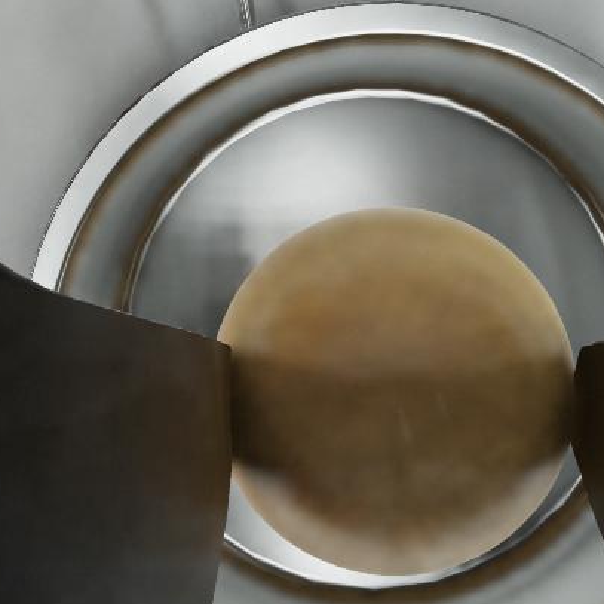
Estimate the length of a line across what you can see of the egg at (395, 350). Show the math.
Actual span ≈ 3.9 cm
Edge pixels: (380, 208), (420, 574)
Span in pixels = sqrt((420 - 380)^2 + (574 - 208)^2) = 368 px
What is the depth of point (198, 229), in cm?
14.8
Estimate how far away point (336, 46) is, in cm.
12.1
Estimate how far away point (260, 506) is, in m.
0.10
